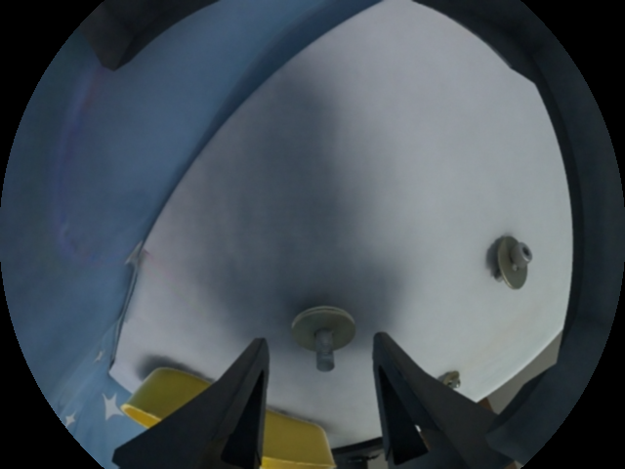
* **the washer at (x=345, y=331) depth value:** 9.9 cm
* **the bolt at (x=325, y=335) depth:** 9.5 cm
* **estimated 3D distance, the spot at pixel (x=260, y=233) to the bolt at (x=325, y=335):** 5.7 cm
